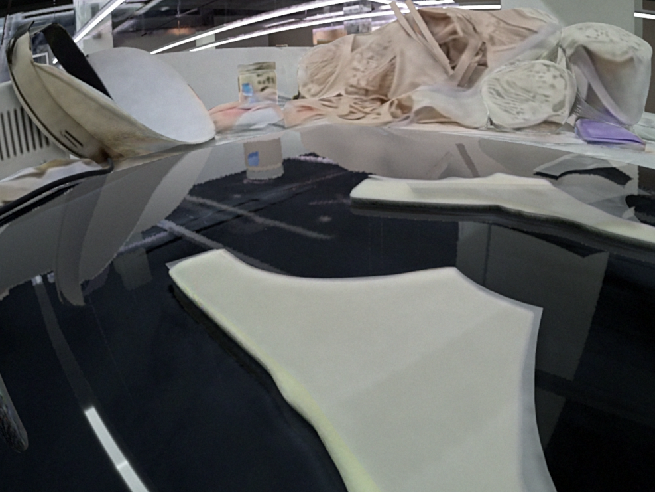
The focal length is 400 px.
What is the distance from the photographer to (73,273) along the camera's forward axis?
0.135 m

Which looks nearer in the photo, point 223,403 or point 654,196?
point 223,403

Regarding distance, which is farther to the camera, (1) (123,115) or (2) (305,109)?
(2) (305,109)

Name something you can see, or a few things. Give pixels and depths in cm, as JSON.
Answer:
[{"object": "off-white cup", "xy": [516, 105], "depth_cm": 45.2}, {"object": "sun visor", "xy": [93, 100], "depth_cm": 31.2}]

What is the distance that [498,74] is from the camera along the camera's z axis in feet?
1.634

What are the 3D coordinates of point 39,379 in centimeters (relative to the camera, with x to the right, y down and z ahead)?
(-7.3, 3.3, 8.0)

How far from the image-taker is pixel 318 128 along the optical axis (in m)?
0.445

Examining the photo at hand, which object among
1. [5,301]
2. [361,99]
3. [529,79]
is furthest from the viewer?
[361,99]

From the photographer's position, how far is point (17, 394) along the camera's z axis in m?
0.075

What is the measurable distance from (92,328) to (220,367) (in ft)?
0.152

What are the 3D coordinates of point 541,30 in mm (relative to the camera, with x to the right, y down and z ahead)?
(304, -316, 472)

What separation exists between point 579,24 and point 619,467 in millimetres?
611

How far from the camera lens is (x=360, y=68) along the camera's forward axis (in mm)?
665

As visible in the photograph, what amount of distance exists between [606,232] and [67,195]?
329 mm

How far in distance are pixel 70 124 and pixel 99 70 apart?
17.8cm

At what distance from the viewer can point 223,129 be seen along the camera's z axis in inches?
19.39

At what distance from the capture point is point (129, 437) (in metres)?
0.066

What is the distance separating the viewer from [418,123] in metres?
0.486
